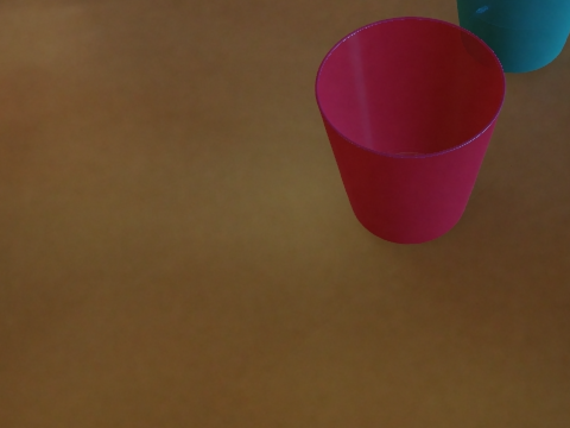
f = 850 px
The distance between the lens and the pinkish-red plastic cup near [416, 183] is 343 millimeters.
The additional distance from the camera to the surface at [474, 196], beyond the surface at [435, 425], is 61 millimeters.
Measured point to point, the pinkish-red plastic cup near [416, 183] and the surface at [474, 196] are 82 millimeters apart.
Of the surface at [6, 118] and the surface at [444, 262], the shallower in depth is the surface at [444, 262].
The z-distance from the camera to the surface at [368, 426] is 356 millimeters.
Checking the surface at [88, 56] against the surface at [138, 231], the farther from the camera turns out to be the surface at [88, 56].
